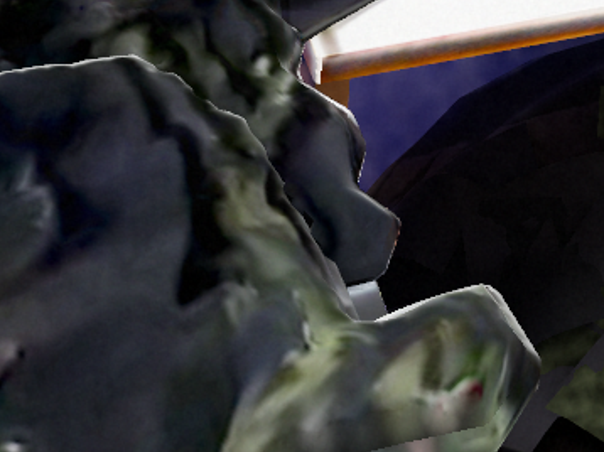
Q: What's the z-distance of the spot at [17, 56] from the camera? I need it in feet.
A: About 9.7 feet
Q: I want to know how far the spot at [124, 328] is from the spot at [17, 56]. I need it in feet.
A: About 1.2 feet
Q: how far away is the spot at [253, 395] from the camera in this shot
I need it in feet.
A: About 8.9 feet
